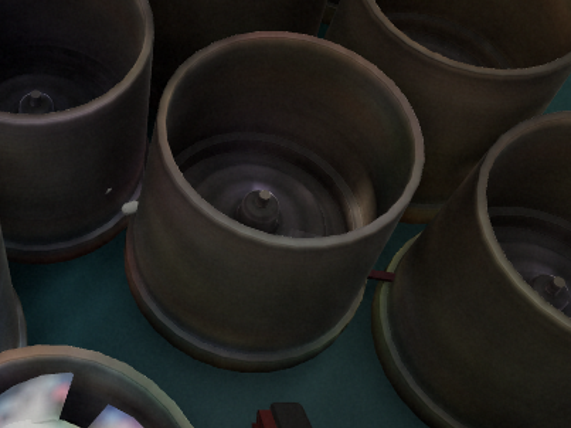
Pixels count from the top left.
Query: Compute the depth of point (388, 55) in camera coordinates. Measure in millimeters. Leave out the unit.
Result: 218
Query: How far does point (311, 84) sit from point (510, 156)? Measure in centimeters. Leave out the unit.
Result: 4.7
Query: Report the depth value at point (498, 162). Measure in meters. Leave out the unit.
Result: 0.214
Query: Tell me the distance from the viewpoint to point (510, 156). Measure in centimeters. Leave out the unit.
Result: 21.6
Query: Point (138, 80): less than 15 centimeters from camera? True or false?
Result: false
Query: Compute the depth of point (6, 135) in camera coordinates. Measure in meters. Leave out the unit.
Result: 0.183
